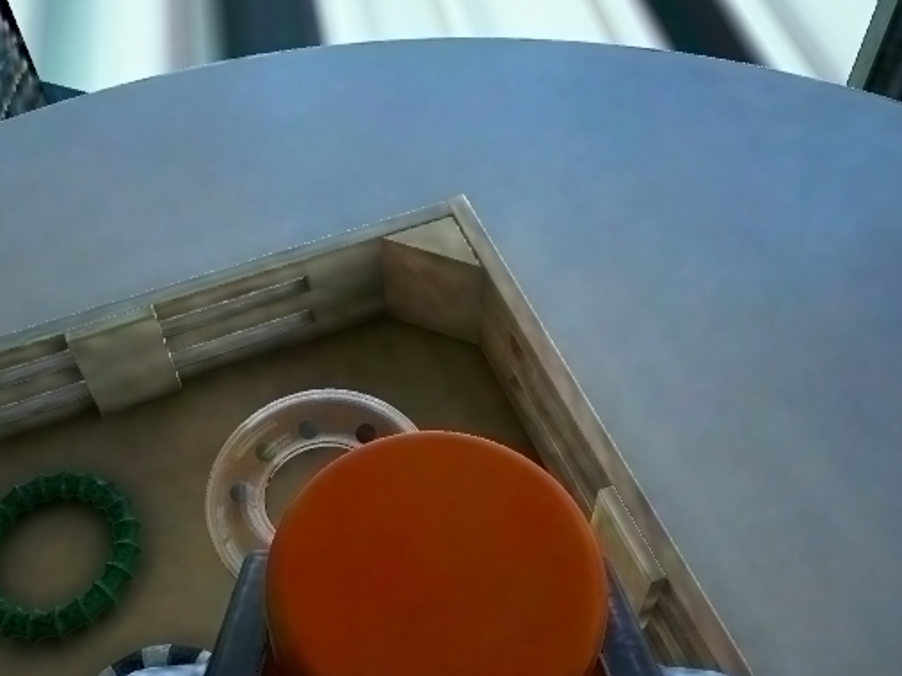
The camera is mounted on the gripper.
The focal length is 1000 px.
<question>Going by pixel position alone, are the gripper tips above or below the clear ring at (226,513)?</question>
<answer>Below</answer>
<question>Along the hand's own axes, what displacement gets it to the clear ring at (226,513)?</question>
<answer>Left 0.063 m, down 0.066 m, forward 0.185 m</answer>
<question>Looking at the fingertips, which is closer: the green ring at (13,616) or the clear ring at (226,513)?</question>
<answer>The clear ring</answer>
